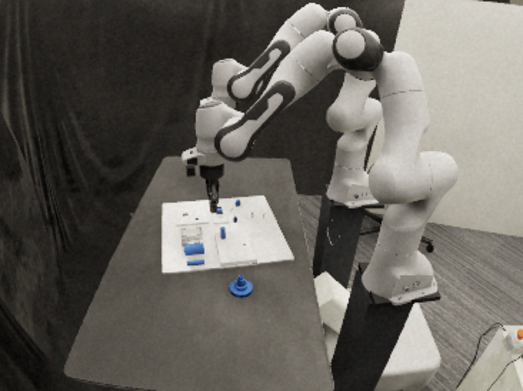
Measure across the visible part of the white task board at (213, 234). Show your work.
Physical span ≈ 37.8 cm
Endpoints: (163, 238), (279, 229)
Span in the image = √((279 − 163)² + (238 − 229)²) = 116 px
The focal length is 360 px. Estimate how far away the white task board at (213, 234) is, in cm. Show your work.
Distance from the camera = focal length × physical span ÷ span in the image = 360 × 37.8 ÷ 116 = 117.3 cm
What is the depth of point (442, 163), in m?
0.778
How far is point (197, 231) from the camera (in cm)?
112.7
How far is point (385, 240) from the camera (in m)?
0.862
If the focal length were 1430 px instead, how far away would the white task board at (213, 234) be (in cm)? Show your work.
Distance from the camera = focal length × physical span ÷ span in the image = 1430 × 37.8 ÷ 116 = 466.0 cm
